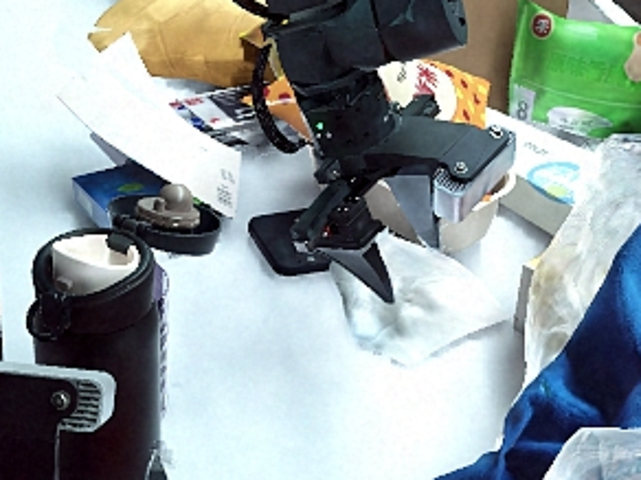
camera-to-point at [121, 312] distance: 25.0 in
Euclidean the green package at [569, 88]–the flat sheet at [154, 130]: 15.1 in
the flat sheet at [154, 130] range from camera: 43.1 in
farther from lens, the green package at [569, 88] or the point at [453, 272]: the green package at [569, 88]
estimated depth of the point at [279, 470]: 32.6 in
depth at the point at [402, 16]: 30.6 in
